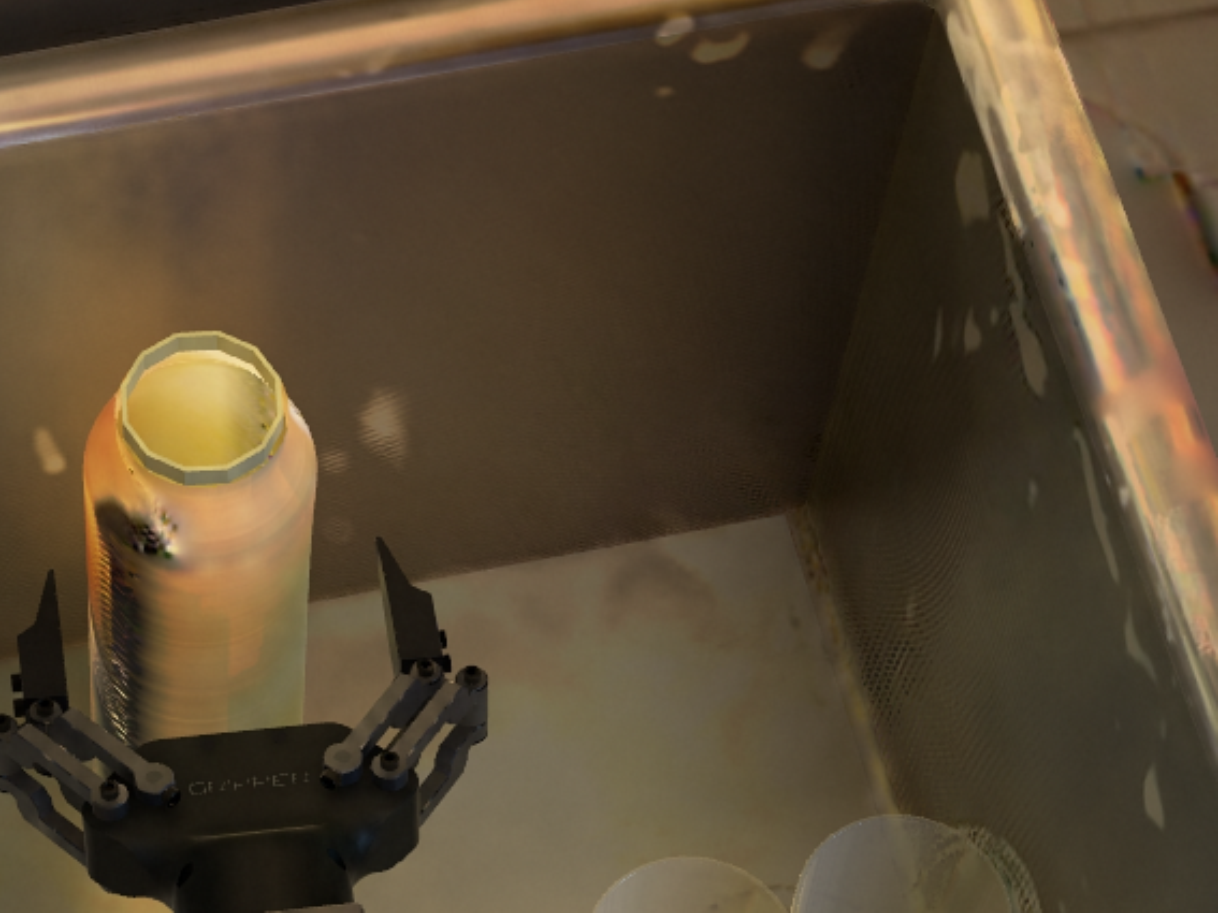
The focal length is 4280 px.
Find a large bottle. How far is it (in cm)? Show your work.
Location: (230, 656)
Edges: (86, 540), (310, 540)
Size in the image = 310 - 86 = 224 px
True size: about 6.4 cm
Distance from the camera = focal length * true size / size in the image = 4280 * 6.4 / 224 = 122.3 cm
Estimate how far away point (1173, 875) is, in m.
1.146
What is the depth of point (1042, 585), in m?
1.219
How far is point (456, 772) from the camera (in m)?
1.214
